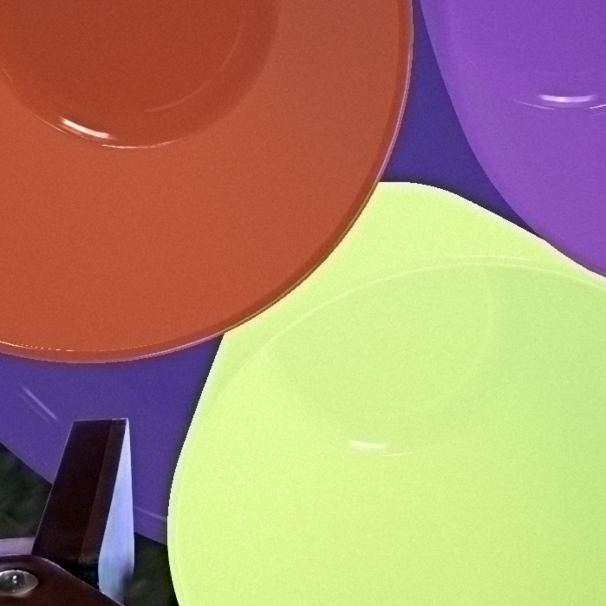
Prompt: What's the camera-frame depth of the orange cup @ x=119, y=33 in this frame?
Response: About 212 mm.

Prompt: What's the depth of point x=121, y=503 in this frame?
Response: About 141 mm.

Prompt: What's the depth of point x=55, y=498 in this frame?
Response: About 131 mm.

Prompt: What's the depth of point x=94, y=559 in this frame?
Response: About 118 mm.

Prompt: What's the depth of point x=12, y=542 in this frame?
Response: About 128 mm.

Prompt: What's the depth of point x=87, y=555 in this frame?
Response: About 119 mm.

